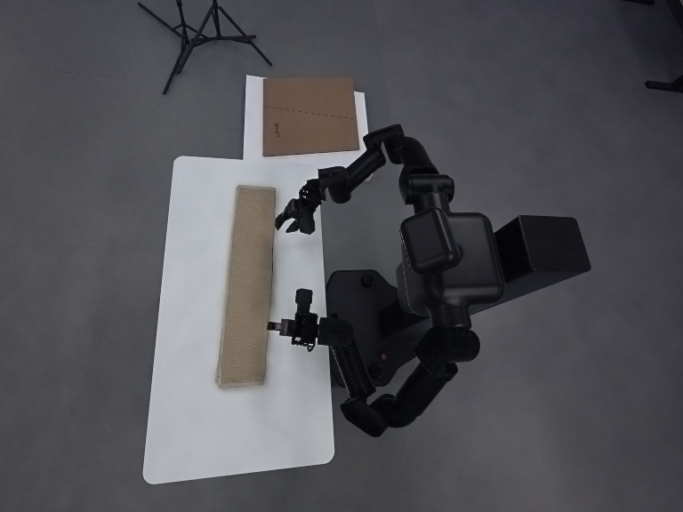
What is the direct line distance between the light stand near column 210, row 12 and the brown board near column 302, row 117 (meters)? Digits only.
0.90

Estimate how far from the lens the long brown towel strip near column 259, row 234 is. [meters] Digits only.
1.48

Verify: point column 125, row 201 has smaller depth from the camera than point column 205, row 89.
Yes

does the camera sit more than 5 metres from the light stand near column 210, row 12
No

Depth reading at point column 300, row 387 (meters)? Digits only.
1.32

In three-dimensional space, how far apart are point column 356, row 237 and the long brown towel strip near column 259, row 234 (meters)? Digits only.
1.07

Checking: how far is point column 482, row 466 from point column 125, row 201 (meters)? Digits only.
2.62

